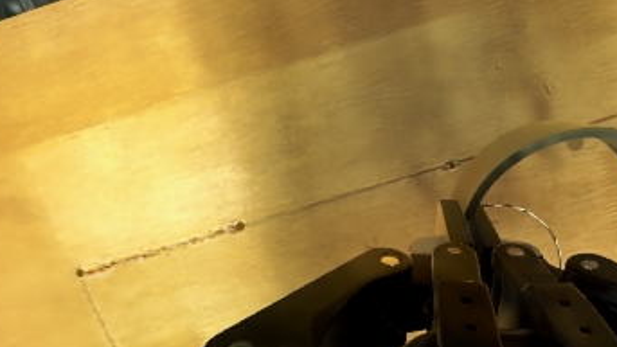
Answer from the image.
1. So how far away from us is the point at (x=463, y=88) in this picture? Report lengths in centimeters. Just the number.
24.5
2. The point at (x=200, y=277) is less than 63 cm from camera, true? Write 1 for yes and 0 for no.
1
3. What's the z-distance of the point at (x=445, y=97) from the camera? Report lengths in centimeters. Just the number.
24.7
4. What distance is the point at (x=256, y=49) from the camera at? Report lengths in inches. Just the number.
10.3
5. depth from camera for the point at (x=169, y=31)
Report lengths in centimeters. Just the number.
27.0
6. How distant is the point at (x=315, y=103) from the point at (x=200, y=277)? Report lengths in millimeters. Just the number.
124
